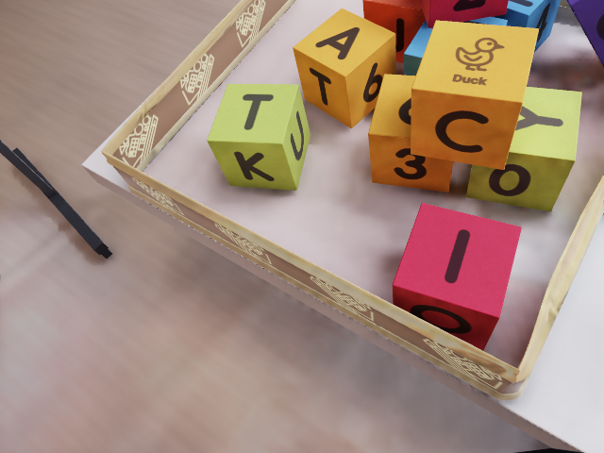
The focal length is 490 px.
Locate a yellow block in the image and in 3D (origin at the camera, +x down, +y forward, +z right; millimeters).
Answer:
(461,93), at (-61, 225, 73)

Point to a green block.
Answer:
[251,146]

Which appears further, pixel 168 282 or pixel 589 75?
pixel 168 282

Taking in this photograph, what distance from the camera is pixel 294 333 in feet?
3.50

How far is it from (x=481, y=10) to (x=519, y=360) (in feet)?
0.71

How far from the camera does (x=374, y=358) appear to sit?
1.01 m

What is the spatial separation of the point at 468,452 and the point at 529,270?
74.8cm

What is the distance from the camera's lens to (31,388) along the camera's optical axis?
1.11 m

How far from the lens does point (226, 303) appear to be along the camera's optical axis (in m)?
1.13

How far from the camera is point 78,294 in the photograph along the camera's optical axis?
1.22m

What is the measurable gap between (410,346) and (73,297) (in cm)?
114.6

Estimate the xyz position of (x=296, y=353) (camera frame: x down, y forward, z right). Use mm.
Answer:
(272, 1044, -11)

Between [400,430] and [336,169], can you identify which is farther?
[400,430]

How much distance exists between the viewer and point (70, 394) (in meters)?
1.08

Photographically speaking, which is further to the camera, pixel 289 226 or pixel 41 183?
pixel 41 183

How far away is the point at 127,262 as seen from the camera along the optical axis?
124.0cm

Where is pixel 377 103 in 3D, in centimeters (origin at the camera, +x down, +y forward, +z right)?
(-7.5, 29.7, 4.6)

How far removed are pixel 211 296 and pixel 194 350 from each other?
0.13 m

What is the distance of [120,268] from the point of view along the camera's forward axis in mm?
1235
